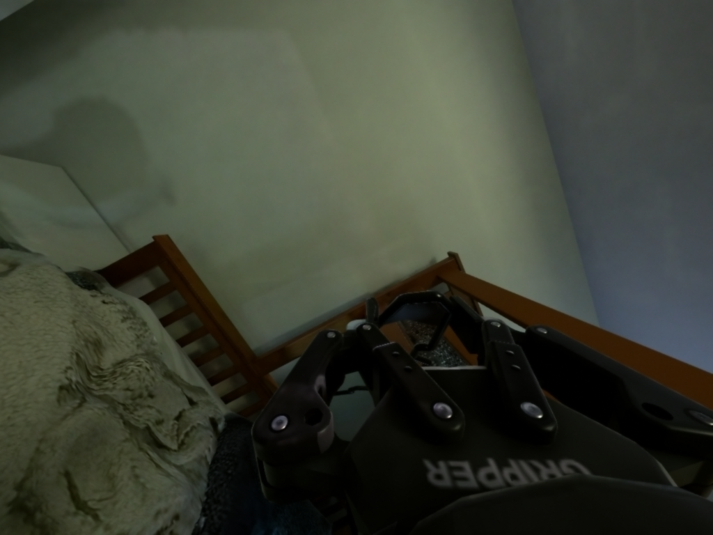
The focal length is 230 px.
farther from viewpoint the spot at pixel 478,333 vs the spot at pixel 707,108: The spot at pixel 707,108
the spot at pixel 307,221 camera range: 95 centimetres
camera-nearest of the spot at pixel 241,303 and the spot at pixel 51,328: The spot at pixel 51,328
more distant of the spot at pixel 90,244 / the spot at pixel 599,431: The spot at pixel 90,244
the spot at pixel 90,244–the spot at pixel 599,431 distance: 122 centimetres
